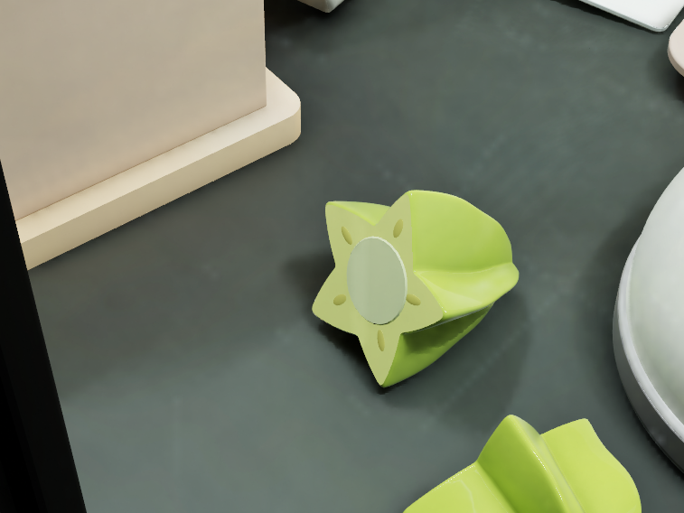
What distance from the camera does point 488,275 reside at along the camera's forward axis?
339mm

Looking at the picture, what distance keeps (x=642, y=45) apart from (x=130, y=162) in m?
0.18

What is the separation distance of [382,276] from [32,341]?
0.569 feet

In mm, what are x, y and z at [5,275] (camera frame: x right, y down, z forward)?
(-39, 2, 151)

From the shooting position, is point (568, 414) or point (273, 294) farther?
point (273, 294)

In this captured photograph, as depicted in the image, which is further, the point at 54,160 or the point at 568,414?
the point at 54,160

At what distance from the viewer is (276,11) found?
454 mm

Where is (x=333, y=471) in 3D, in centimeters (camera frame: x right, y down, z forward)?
(-0.2, 5.3, 32.1)

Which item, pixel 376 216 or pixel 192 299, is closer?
pixel 376 216

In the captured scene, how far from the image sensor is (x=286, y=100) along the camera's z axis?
1.321 feet

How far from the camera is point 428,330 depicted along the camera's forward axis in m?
0.33

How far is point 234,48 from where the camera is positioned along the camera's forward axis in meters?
0.38

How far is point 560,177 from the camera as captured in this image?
396 mm

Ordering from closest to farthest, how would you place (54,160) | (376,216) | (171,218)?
1. (376,216)
2. (54,160)
3. (171,218)

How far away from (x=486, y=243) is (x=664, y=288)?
49mm

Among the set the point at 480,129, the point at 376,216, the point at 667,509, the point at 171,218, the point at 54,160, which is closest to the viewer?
the point at 667,509

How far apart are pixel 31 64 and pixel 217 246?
7.5 centimetres

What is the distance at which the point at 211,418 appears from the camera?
1.089 feet

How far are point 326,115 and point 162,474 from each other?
14.2 cm

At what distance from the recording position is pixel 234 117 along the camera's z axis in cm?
39.4

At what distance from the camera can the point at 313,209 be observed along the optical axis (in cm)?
38.6

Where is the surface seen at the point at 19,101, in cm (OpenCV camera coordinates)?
(-8.3, -4.0, 34.0)

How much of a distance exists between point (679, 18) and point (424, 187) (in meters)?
0.13
